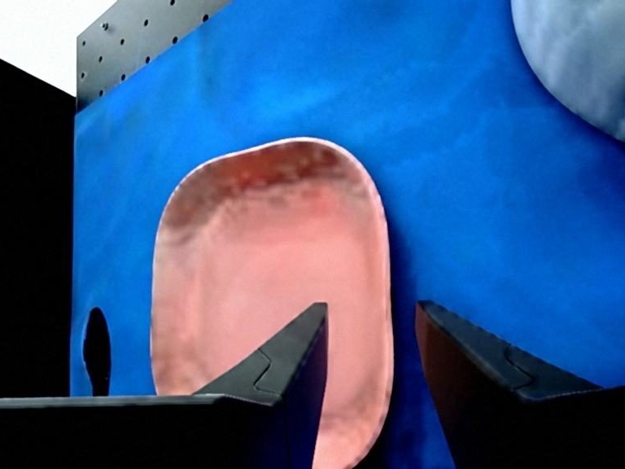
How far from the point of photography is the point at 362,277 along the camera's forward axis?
15.6cm

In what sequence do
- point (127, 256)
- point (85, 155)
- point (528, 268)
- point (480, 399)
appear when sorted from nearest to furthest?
point (480, 399), point (528, 268), point (127, 256), point (85, 155)

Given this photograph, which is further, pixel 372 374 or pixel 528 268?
pixel 372 374

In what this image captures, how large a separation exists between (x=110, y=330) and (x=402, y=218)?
21.4cm

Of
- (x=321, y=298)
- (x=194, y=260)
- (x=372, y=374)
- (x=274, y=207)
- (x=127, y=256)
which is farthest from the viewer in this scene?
(x=127, y=256)

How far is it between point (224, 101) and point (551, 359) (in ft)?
0.67

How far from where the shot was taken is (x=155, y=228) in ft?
0.81

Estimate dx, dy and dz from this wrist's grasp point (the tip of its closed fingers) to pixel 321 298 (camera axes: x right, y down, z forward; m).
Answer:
(-0.013, 0.004, 0.058)

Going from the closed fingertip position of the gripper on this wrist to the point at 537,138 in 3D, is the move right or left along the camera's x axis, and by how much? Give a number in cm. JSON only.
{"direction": "right", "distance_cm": 6.0}

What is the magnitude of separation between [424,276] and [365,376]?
47 mm

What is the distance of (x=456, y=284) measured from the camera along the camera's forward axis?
136mm

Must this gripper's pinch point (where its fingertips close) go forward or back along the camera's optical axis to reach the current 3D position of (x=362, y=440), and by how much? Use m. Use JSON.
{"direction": "forward", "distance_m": 0.022}

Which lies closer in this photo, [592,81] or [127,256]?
[592,81]

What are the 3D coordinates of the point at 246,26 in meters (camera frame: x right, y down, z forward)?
(-0.037, -0.118, 0.217)

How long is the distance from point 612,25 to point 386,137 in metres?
0.09

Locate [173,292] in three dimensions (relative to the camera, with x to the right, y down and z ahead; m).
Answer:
(-0.072, 0.031, 0.206)

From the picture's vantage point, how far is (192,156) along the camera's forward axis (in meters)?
0.23

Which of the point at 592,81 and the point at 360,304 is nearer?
the point at 592,81

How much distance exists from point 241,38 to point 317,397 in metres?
0.20

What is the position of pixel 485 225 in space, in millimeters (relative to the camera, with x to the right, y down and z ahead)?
(64, -3, 132)

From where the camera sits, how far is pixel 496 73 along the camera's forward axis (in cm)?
13.4

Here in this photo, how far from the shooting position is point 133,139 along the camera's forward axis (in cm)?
27.1

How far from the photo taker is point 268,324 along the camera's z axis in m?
0.18

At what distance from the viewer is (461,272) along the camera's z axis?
0.445 ft

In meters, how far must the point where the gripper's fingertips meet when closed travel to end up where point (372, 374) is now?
0.05

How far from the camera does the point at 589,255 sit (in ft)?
0.37

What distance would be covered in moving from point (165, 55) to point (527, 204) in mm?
244
